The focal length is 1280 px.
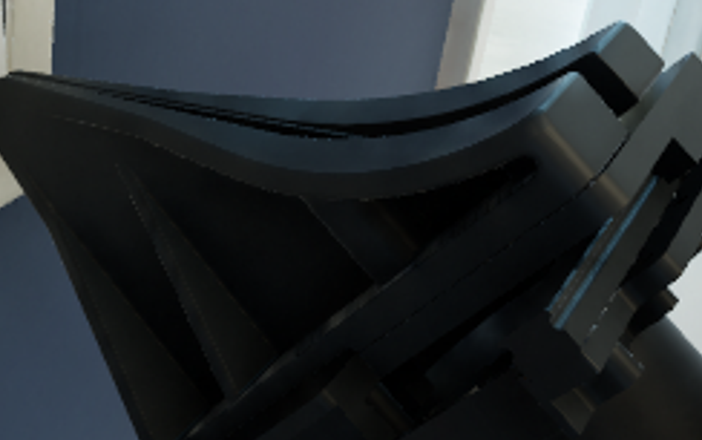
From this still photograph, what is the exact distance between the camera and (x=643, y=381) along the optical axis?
197mm

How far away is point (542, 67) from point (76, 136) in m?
0.084

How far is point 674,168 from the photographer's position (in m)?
0.198

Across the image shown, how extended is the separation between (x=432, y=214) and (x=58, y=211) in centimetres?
7.8

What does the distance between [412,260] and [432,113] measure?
2.8cm

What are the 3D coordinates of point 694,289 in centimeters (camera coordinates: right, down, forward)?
(38.0, 7.7, 147.7)

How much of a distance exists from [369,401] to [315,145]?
0.042 m

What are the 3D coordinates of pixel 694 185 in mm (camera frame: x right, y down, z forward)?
(50, -5, 196)

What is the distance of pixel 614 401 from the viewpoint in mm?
194

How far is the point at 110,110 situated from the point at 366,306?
2.49 inches

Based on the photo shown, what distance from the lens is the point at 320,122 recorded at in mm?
219

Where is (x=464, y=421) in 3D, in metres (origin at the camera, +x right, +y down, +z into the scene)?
(0.015, 0.028, 0.179)

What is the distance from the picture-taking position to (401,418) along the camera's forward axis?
201 mm

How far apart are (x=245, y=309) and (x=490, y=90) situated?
5.7 centimetres

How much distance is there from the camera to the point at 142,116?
0.222 metres

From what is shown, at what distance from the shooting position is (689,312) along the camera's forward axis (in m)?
1.492

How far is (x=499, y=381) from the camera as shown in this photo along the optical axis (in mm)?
174

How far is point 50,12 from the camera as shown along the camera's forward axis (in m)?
0.268
